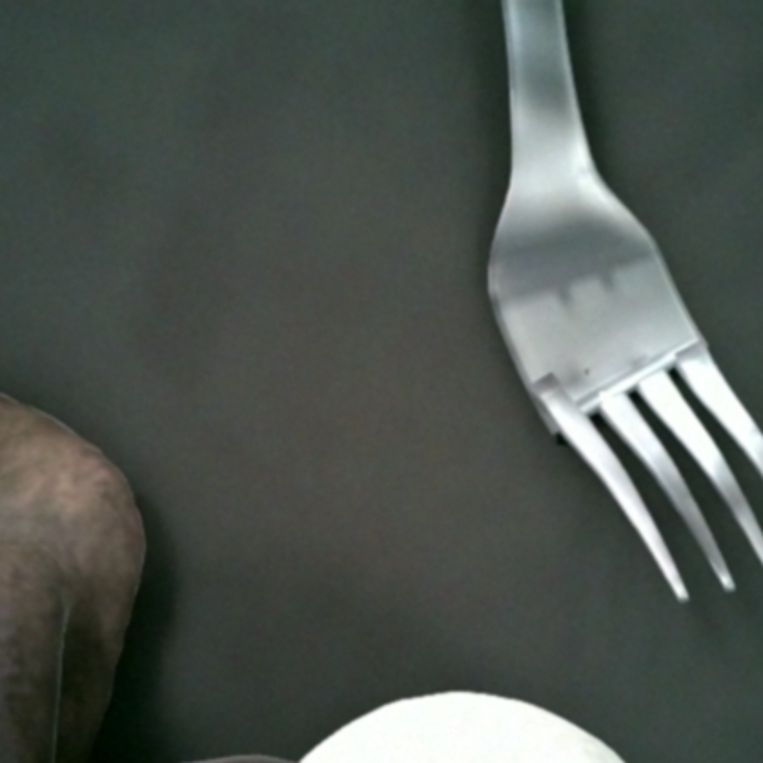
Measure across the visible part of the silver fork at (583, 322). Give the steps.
Physical span ≈ 2.3 cm
Edges: (511, 357), (673, 281)
Apparent span = √((673 - 511)² + (357 - 281)²) = 179 px
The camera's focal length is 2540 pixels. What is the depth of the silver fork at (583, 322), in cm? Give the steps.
Distance from the camera = focal length · physical span / apparent span = 2540 · 2.3 / 179 = 32.6 cm
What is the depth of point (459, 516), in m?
0.326
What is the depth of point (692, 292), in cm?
32.7
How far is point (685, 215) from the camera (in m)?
0.329
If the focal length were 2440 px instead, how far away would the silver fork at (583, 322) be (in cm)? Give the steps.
Distance from the camera = focal length · physical span / apparent span = 2440 · 2.3 / 179 = 31.4 cm
